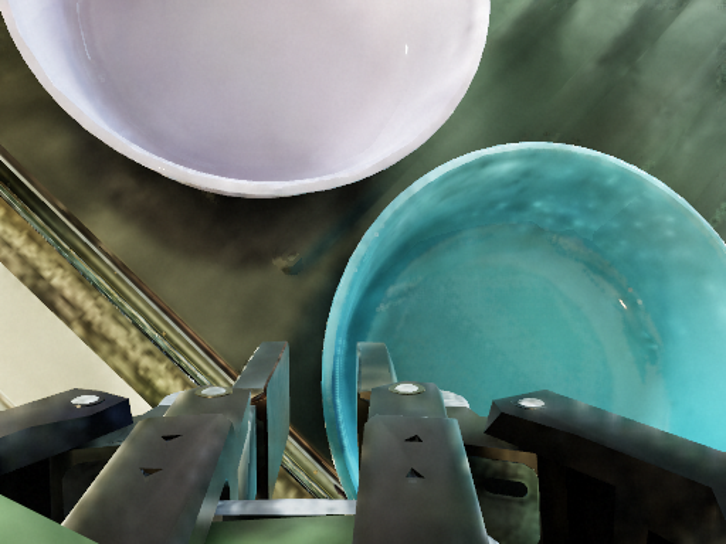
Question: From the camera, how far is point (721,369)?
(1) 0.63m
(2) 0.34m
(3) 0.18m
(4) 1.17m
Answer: (3)

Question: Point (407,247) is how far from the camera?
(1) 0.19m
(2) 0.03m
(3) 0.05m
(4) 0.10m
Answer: (1)

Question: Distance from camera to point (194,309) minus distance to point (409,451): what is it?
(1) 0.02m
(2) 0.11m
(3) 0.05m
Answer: (2)

